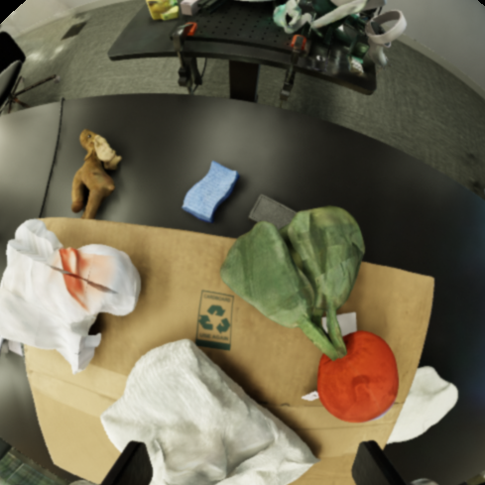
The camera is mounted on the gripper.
Suppose you drive the end effector forward by 4 centimetres. Would you still come up short of the white towel located at (242, 455)? Yes or no?
Answer: yes
Suppose you drive the end effector forward by 20 centimetres. Would you still come up short of the surface at (147, 360)? Yes or no?
Answer: no
Suppose you drive the end effector forward by 20 centimetres. Would you still come up short of the blue sponge located at (205, 197)? Yes or no?
Answer: yes
Suppose you drive the end effector forward by 2.7 centimetres. Would you still come up short of the crumpled white cloth located at (79, 286)? Yes or no?
Answer: yes
Suppose you drive the end effector forward by 6.8 centimetres. Would you still come up short of the surface at (182, 322)? Yes or no?
Answer: yes
